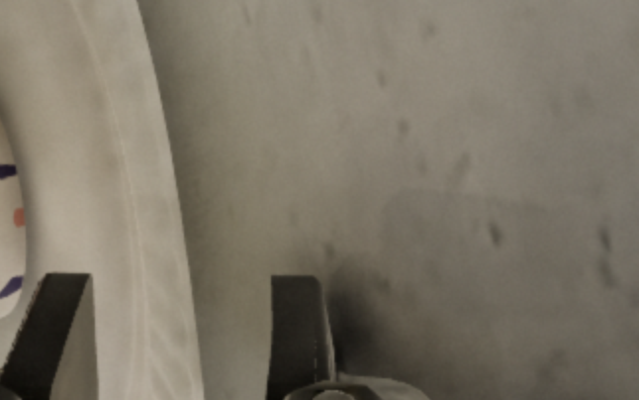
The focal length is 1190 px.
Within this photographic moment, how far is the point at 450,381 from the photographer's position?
0.504 feet

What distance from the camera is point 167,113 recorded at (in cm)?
20.0

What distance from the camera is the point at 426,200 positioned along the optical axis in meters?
0.151

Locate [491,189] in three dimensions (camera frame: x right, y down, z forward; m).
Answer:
(0.020, -0.001, 0.141)

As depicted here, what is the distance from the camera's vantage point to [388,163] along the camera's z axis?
6.12 inches

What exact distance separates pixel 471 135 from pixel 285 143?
39mm

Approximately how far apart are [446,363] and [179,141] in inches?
2.64

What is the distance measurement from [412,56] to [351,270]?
0.034 meters

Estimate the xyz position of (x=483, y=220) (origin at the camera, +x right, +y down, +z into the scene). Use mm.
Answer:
(19, 2, 143)

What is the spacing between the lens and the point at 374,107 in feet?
0.510

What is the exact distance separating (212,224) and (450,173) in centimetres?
5.9

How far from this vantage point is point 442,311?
0.152m

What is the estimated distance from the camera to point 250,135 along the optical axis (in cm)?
18.1

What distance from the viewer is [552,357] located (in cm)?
13.8

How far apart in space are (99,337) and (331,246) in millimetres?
82

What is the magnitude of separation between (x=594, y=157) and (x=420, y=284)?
1.38 inches

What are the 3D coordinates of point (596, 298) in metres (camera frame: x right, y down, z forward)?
(0.030, 0.011, 0.131)

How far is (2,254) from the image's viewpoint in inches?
9.85
